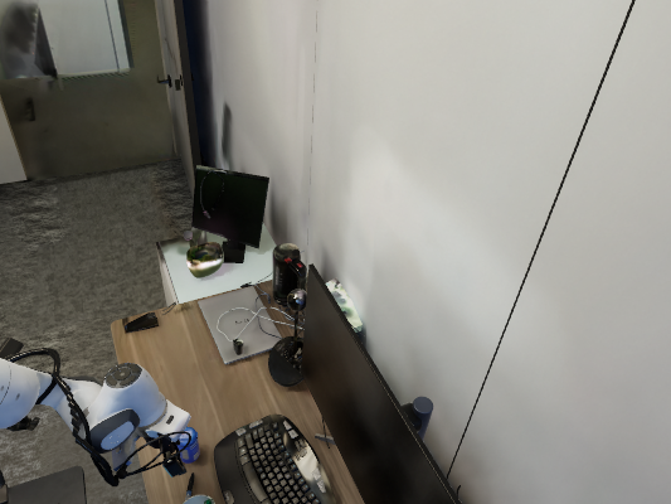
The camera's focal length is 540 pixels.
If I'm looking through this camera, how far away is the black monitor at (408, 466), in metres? 1.03m
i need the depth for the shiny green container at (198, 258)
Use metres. 2.24m
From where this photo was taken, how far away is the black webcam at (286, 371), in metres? 1.66m
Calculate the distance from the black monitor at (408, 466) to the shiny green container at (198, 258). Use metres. 1.46m
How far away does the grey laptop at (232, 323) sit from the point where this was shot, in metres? 1.83m
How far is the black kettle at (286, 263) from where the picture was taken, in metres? 1.84m
